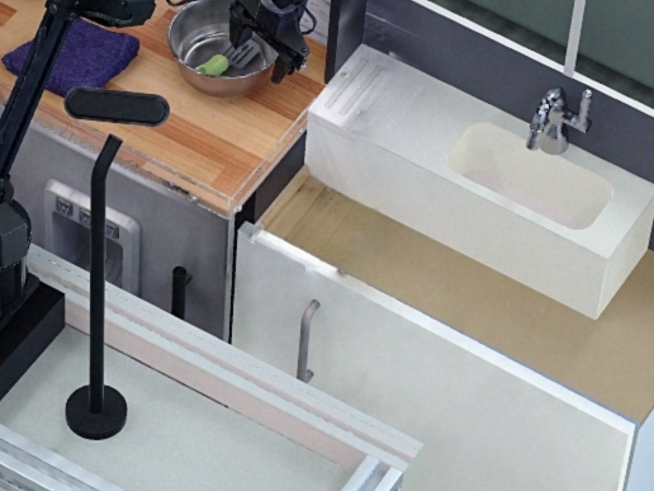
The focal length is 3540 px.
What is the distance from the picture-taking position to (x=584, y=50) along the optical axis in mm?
4338

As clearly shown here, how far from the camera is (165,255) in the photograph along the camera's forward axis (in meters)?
3.686

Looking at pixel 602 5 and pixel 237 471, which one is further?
pixel 602 5

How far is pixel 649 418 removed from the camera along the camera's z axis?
3522mm

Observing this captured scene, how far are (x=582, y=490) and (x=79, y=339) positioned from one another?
21.23 inches

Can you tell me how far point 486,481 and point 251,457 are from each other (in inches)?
14.45

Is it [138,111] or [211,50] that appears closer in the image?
[138,111]

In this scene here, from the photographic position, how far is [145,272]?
12.227 feet

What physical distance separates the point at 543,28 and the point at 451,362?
885mm

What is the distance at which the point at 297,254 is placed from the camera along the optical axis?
3.605 m

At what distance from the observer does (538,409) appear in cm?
354.2

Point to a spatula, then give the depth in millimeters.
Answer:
(223, 62), 3636 millimeters

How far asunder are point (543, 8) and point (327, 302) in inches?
32.84

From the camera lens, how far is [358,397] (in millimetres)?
3703

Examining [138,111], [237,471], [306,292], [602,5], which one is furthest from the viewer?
[602,5]

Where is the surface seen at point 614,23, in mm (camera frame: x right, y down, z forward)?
(347, -268, 4277)

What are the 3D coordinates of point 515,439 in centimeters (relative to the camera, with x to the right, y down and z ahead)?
(19.2, 19.7, 359.9)

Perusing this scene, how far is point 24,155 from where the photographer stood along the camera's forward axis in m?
3.703
